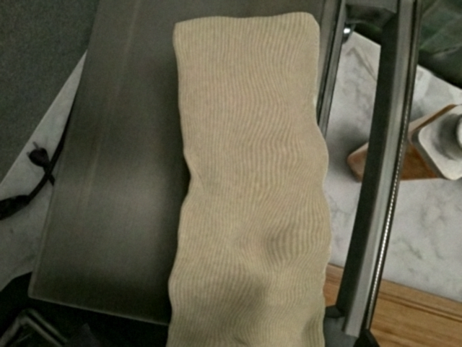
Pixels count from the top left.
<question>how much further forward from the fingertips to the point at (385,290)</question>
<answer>0.244 m.</answer>
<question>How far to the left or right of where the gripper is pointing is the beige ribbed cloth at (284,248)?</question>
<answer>Right 0.033 m.</answer>
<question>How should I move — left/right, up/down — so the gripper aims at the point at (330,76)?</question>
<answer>Right 0.080 m / up 0.108 m.</answer>
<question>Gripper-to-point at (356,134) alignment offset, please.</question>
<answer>Right 0.199 m / up 0.046 m.</answer>
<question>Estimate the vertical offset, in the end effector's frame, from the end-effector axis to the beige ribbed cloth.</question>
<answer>Up 0.004 m.</answer>
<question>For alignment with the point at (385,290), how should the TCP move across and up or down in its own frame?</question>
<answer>Right 0.223 m / down 0.170 m.</answer>
